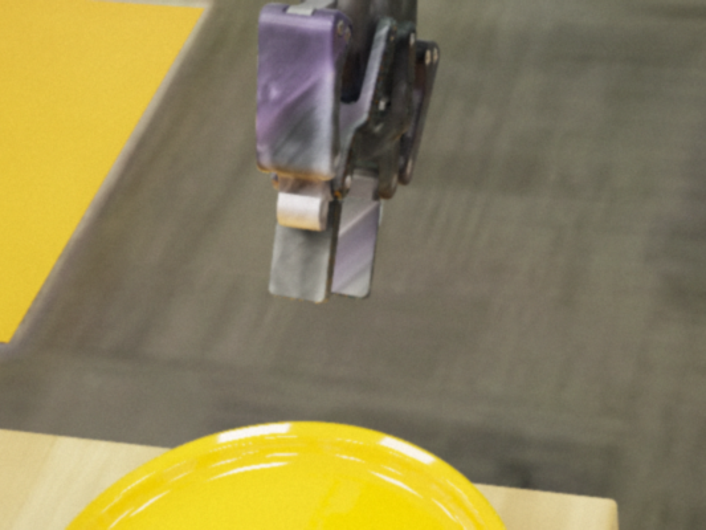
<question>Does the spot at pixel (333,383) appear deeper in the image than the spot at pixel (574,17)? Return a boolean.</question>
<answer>false</answer>
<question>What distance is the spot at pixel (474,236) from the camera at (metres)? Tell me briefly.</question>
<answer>Approximately 2.10 metres.</answer>
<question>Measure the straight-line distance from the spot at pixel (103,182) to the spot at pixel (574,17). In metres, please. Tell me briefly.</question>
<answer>About 0.55 metres.</answer>
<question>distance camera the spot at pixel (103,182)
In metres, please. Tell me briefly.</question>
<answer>About 2.23 metres from the camera.</answer>
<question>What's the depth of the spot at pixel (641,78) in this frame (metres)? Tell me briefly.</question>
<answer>2.27 metres.</answer>
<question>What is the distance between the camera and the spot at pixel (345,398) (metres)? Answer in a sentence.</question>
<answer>Its depth is about 1.94 metres.</answer>
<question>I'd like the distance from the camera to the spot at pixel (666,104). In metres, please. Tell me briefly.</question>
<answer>2.23 metres or so.</answer>
